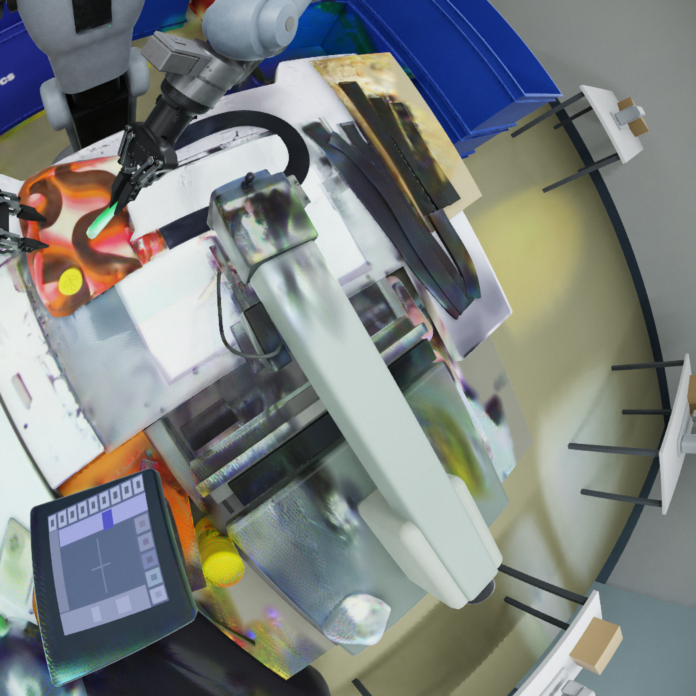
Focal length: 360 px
**Question:** How far is the cardboard sheet at <373, 66> away from the yellow cylinder at <219, 550> (cm)?
**Answer:** 130.8

**Question:** How far is pixel <387, 552> away from the control screen at <82, 569> (cm)?
**Answer:** 59.8

**Question:** How far is pixel <95, 268> away from pixel <467, 518> (cm)?
**Answer:** 79.6

**Question:** How far is pixel <501, 65> away from pixel <314, 246> (cm)?
**Answer:** 125.0

**Question:** How far is pixel <318, 614> away from pixel <214, 472> (cm)?
**Answer:** 39.0

**Question:** Estimate the distance from the camera to the yellow cylinder at <219, 550>. [cm]
**Answer:** 53.1

